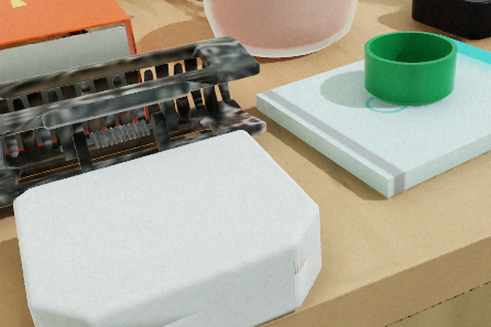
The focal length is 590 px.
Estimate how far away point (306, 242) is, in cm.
12.3
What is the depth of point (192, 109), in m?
0.204
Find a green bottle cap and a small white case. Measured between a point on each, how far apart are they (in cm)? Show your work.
Green bottle cap: at (415, 64), depth ≈ 18.4 cm
Small white case: at (93, 243), depth ≈ 12.0 cm
Difference in the image plane ≈ 8.9 cm
Depth difference = 18.4 - 12.0 = 6.4 cm
Distance = √(difference in the image plane² + depth difference²) = √(8.9² + 6.4²) = 11.0 cm
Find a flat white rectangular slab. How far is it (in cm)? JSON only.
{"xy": [322, 109], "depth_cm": 19.4}
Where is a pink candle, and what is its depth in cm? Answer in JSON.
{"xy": [271, 6], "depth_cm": 23.1}
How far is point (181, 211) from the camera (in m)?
0.128
